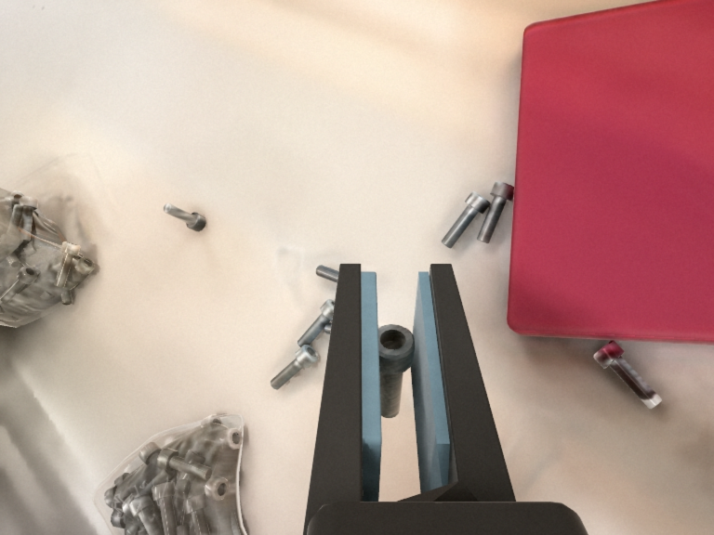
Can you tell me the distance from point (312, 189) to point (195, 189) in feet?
0.258

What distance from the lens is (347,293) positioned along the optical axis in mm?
114

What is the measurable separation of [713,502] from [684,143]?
0.414 feet

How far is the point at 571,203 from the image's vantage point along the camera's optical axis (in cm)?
23.6

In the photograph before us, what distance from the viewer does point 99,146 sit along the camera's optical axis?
0.394 metres

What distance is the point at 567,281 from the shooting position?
22.9 centimetres

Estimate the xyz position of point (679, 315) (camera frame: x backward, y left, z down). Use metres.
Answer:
(-0.210, -0.111, 0.017)

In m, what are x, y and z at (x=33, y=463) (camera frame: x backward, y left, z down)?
(-0.345, 0.184, 0.112)

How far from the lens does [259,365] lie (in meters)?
0.295

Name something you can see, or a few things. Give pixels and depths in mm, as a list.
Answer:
- screw [642,391]: 214 mm

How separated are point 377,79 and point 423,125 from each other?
0.040m

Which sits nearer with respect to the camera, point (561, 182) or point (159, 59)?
point (561, 182)

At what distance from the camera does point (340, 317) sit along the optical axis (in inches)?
4.33

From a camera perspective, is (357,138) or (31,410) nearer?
(357,138)

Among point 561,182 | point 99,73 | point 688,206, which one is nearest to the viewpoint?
point 688,206

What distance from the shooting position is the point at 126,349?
0.337 meters

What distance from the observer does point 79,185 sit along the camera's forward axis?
0.393 metres

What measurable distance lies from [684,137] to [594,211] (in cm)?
4.1
